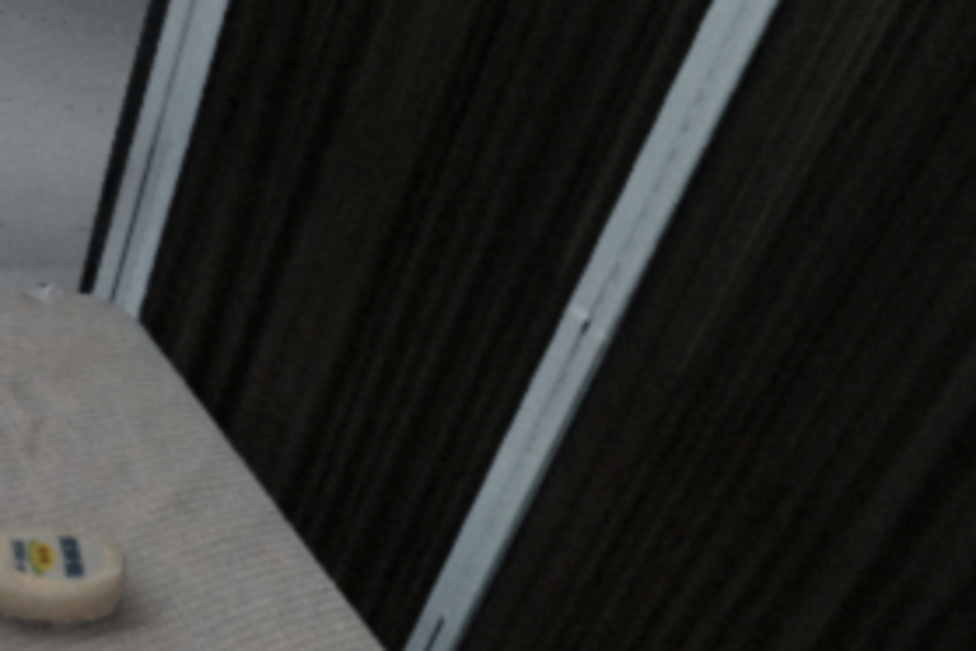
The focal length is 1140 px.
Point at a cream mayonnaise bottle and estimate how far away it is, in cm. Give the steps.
Location: (1, 568)
Edge pixels: (10, 615), (21, 529)
Size in pixels = sqrt((21 - 10)**2 + (615 - 529)**2) = 87 px
Actual size ~ 6.5 cm
Distance = focal length * actual size / size in pixels = 1140 * 6.5 / 87 = 85.2 cm
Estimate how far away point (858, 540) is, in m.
0.93
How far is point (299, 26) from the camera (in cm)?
123.4
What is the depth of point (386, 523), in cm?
129.3
